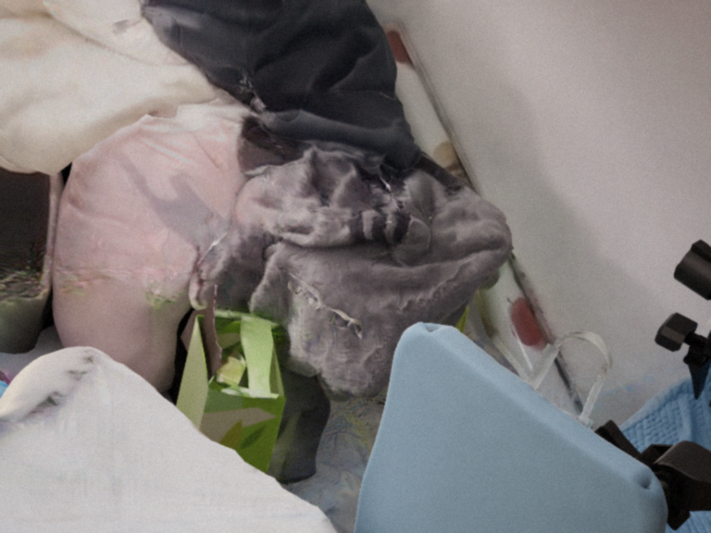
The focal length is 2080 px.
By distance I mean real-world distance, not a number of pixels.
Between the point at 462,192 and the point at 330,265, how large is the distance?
0.817 ft

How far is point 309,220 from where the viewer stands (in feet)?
10.046

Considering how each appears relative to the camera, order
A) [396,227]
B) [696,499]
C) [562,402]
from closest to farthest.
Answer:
[696,499], [396,227], [562,402]

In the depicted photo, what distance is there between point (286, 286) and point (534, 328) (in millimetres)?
492

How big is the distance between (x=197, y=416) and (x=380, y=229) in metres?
0.384

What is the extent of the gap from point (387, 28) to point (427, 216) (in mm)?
393

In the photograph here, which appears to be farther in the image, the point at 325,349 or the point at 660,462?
the point at 325,349

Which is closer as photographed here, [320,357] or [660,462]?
[660,462]

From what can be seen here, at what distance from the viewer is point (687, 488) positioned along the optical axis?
7.759ft

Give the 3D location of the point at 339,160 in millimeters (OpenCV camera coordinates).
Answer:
(-24, -159, 3120)

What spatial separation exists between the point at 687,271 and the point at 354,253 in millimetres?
497

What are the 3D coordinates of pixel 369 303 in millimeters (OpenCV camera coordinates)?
(21, 54, 3065)

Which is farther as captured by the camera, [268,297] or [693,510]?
[268,297]

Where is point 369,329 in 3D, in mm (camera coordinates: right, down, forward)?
(21, 94, 3085)

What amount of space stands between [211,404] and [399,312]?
312 millimetres

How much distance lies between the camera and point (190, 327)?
3.190m

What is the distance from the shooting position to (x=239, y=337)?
3152mm

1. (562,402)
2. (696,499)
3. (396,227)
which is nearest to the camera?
(696,499)

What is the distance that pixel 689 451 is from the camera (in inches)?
94.26

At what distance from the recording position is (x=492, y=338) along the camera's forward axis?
3328mm

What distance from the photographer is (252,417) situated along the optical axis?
302.4cm

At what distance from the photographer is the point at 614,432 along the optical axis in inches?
95.84

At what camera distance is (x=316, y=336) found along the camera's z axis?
311.2 cm
